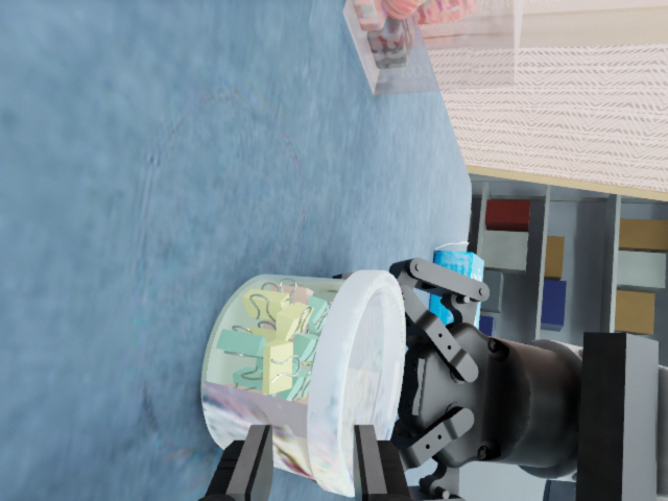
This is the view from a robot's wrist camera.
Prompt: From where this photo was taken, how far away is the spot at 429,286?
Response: approx. 29.1 centimetres

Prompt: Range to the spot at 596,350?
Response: approx. 25.3 centimetres

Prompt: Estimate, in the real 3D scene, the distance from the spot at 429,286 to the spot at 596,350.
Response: approx. 9.6 centimetres

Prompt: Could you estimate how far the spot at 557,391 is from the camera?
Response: approx. 27.0 centimetres

